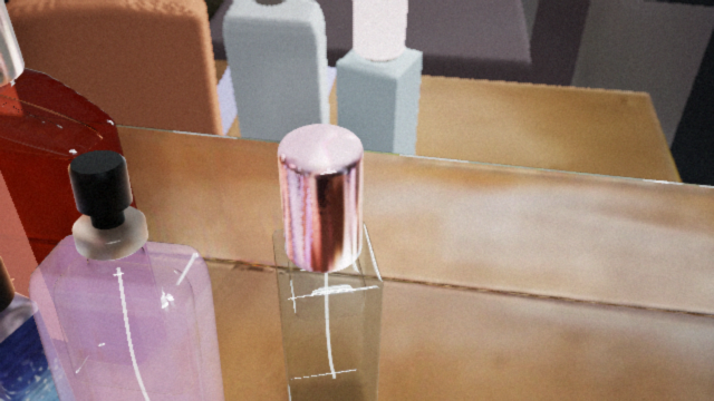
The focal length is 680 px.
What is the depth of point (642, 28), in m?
0.18
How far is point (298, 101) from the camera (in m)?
0.21
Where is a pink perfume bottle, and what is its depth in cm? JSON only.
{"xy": [108, 294], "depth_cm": 15.0}
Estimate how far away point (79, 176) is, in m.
0.14
